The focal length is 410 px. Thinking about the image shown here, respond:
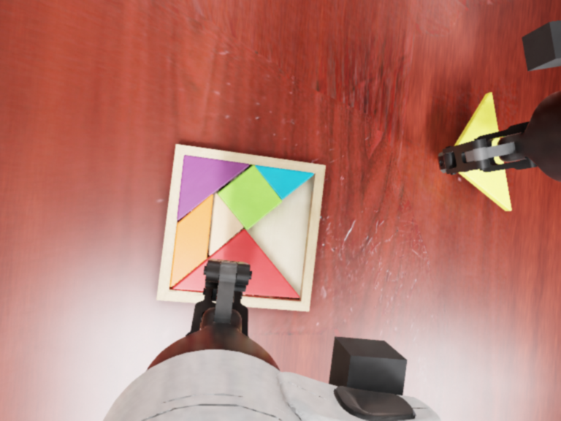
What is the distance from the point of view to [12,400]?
1.341 feet

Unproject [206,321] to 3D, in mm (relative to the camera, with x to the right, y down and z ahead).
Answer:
(-40, 59, 221)

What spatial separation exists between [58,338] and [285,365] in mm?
236

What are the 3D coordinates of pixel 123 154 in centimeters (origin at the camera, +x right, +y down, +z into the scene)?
(-16.1, -5.7, 42.5)

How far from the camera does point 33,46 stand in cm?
41.1

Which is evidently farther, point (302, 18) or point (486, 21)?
point (486, 21)

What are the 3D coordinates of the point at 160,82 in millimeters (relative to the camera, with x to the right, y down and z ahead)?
(-125, -133, 431)

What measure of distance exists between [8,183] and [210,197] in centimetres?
19.7

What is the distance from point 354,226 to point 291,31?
0.741 feet

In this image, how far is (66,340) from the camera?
0.42 metres

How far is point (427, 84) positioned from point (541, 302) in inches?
11.76

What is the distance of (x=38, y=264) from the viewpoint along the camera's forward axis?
0.41m

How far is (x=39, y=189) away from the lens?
1.352 ft

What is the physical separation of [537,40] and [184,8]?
329 mm

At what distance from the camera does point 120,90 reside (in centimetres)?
42.4

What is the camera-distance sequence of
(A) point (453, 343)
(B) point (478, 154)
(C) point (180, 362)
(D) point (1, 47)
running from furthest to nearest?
1. (A) point (453, 343)
2. (D) point (1, 47)
3. (B) point (478, 154)
4. (C) point (180, 362)

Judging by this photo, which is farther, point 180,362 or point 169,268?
point 169,268

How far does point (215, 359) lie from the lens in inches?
5.99

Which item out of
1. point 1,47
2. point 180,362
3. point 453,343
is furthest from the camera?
point 453,343

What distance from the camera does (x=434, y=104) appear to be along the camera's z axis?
481 millimetres

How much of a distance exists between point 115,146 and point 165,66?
9.9cm

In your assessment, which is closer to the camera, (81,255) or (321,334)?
(81,255)

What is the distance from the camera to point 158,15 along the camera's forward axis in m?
0.43
